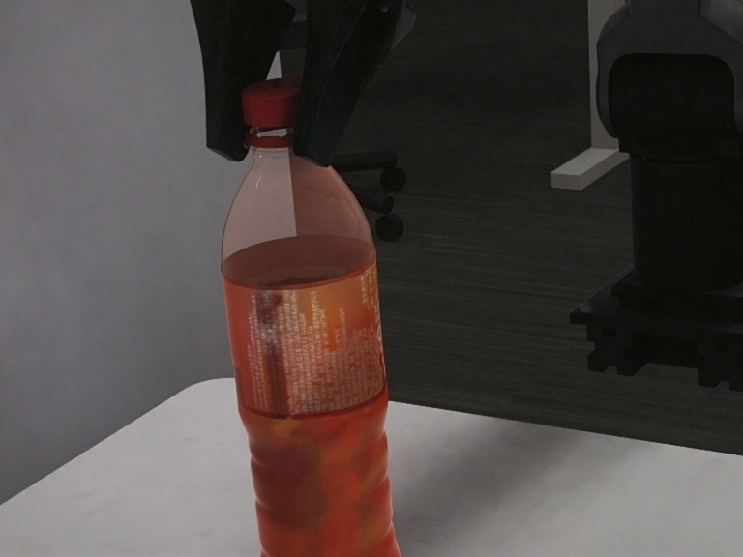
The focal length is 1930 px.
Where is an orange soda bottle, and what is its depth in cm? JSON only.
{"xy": [323, 345], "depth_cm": 74.9}
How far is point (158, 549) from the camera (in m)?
1.01
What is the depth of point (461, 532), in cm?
100.1
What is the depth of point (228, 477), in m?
1.09
